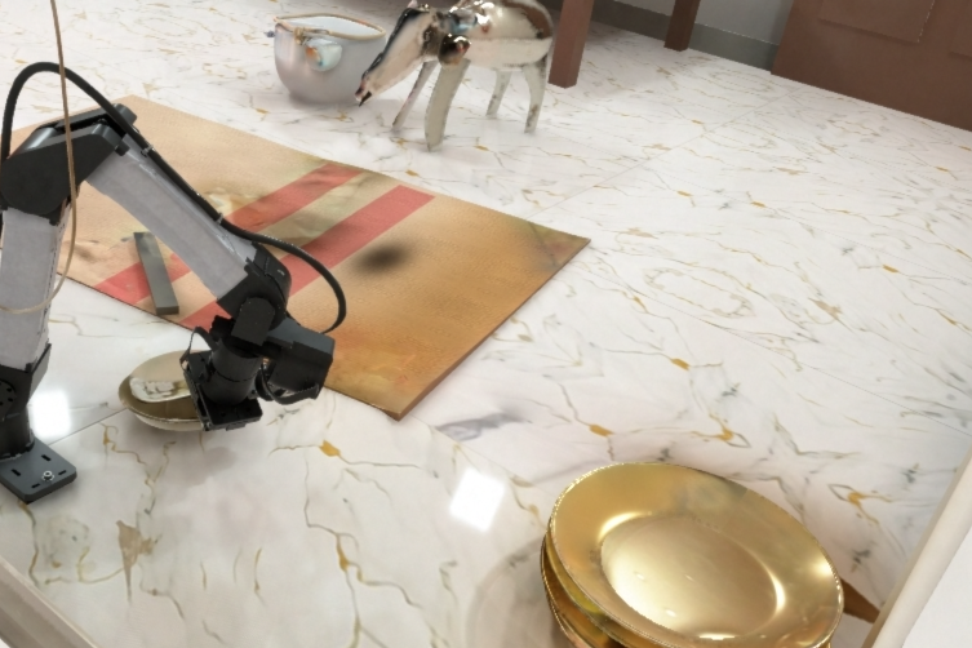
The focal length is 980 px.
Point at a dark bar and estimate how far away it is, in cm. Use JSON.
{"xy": [162, 289], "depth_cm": 153.3}
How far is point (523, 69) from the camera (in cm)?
231.2
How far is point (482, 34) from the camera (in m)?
2.162
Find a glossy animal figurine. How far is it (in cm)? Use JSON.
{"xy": [498, 38], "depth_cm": 218.5}
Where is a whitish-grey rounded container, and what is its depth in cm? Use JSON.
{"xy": [341, 54], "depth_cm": 231.6}
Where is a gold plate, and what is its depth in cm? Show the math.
Position in the image: (633, 558)
Edges: (553, 506), (840, 620)
Apparent size = √((840 - 553)² + (620 - 506)²) = 309 px
Real size ≈ 30.9 cm
Depth = focal length · real size / apparent size = 980 · 30.9 / 309 = 98.0 cm
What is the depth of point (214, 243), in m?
1.002
